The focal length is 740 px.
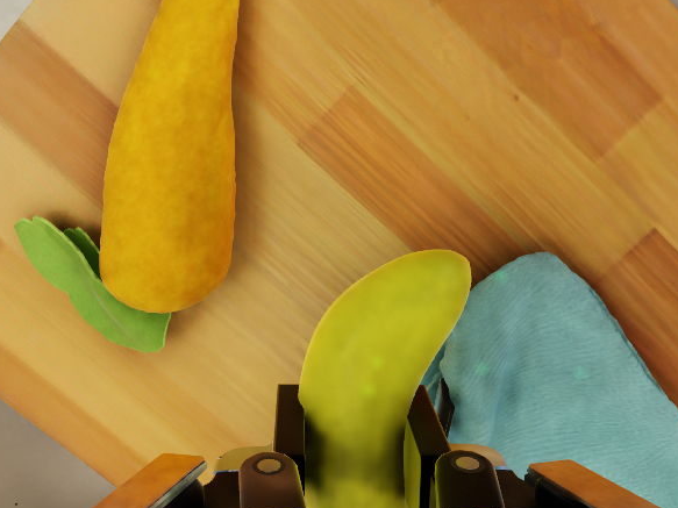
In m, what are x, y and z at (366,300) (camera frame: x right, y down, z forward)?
(0.006, 0.011, 0.170)

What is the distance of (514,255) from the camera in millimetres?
250

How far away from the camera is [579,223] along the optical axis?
0.815ft

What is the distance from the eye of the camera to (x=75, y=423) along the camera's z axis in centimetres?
25.8

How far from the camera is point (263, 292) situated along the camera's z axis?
0.816 ft

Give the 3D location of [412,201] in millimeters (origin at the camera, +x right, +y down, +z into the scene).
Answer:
(24, -17, 243)

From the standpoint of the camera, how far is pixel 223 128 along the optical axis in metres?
0.21

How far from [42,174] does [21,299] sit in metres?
0.04

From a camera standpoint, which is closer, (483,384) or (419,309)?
(419,309)

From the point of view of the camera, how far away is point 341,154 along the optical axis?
0.24m

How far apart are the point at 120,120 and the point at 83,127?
33 mm

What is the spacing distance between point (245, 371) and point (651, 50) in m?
0.17

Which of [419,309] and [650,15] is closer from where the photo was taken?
[419,309]

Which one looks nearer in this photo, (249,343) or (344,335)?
(344,335)

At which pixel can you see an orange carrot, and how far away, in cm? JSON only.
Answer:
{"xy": [194, 19], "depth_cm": 20.1}

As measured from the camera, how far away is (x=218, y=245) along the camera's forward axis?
0.21 meters

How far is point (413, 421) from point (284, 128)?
0.11m

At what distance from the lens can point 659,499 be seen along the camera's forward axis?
0.858ft
